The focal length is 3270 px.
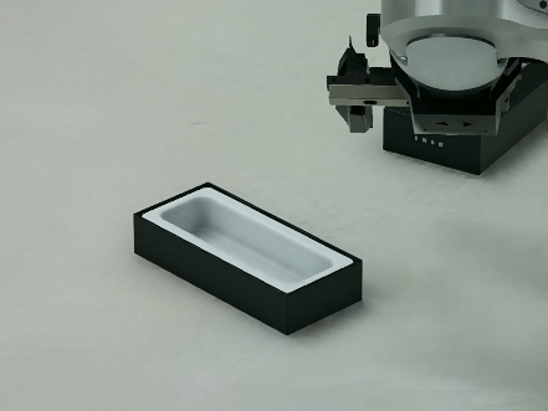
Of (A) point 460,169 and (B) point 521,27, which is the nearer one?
(B) point 521,27

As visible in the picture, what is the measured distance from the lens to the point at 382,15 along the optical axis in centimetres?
130.2

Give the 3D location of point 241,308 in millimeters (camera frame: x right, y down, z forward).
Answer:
(-14, 46, 1451)

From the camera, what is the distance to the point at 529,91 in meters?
1.59

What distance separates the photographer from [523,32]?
1275 mm

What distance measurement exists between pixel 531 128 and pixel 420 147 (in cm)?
6.3

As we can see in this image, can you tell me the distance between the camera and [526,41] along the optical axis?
128.3 centimetres

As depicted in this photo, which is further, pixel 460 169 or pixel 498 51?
pixel 460 169

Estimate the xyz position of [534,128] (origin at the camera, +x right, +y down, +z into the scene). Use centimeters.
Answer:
(12.9, -3.8, 160.8)

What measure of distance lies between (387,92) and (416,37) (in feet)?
0.34

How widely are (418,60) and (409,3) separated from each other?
0.105ft

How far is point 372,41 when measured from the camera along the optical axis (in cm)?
140.3

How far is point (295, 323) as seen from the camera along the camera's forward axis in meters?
1.43

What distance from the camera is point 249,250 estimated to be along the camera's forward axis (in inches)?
58.85

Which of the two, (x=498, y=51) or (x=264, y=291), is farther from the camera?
(x=264, y=291)

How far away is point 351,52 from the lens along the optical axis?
1.41 m

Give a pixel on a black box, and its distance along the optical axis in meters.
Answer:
[267,257], 1.487 meters
